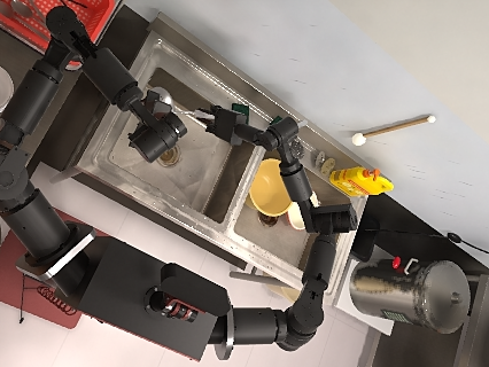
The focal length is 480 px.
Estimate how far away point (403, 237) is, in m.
2.699
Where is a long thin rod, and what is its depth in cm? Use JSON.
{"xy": [359, 140], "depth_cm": 183.0}
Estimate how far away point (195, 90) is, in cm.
178.4
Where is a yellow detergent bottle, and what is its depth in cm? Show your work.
Location: (366, 186)
Opposite edges: (331, 183), (386, 179)
Size in pixels = √((386 − 331)² + (183 − 179)²) = 55 px
Actual size ≈ 23.5 cm
Distance from the camera = focal length × actual size / size in pixels = 480 × 23.5 / 55 = 205.1 cm
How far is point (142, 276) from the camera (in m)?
1.044
